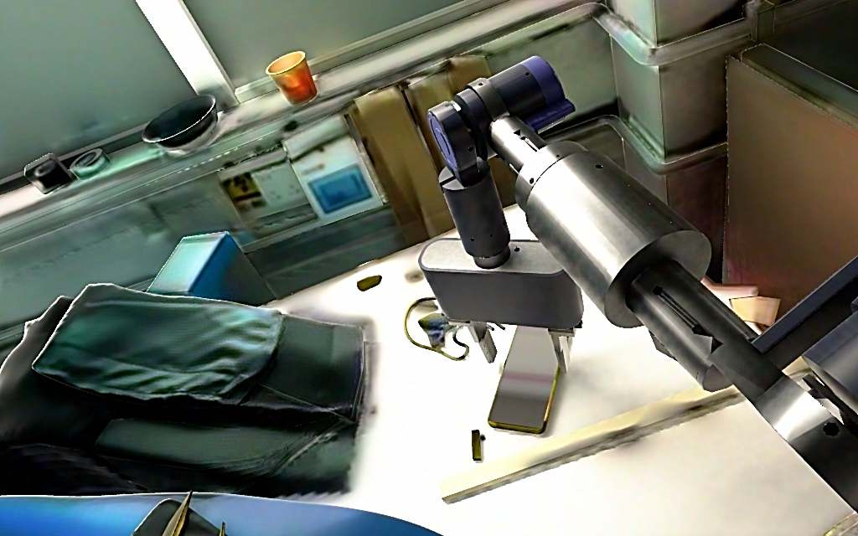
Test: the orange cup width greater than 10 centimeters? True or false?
False.
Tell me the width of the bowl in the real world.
~12.6 centimeters.
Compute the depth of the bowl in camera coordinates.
~102.7 centimeters.
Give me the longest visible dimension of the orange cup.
~9.3 centimeters.
